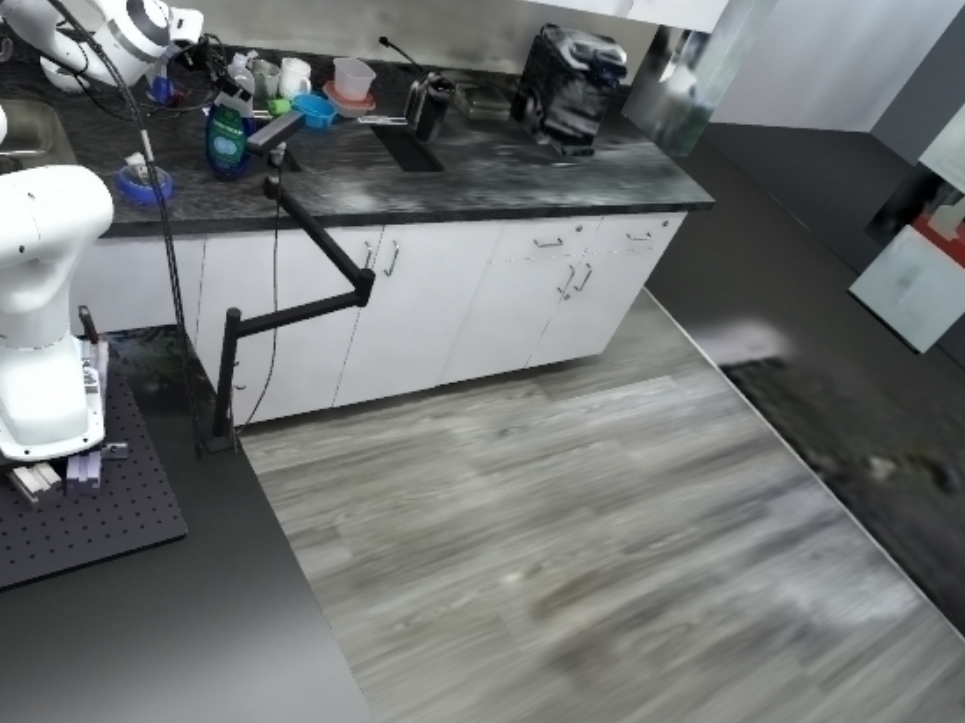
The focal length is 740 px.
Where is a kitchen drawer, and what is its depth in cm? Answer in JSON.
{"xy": [574, 241], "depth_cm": 245.1}
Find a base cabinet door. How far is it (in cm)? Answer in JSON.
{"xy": [393, 318], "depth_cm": 225.4}
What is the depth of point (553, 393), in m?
3.04
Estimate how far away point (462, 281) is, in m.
2.29
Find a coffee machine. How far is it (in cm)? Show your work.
Pixel: (569, 88)
Endpoints: (523, 75), (608, 103)
Size in pixels = sqrt((608 - 523)**2 + (103 - 75)**2) = 89 px
Physical size ~ 30.6 cm
Depth = focal length * physical size / size in pixels = 740 * 30.6 / 89 = 254.4 cm
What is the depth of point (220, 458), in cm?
133.7
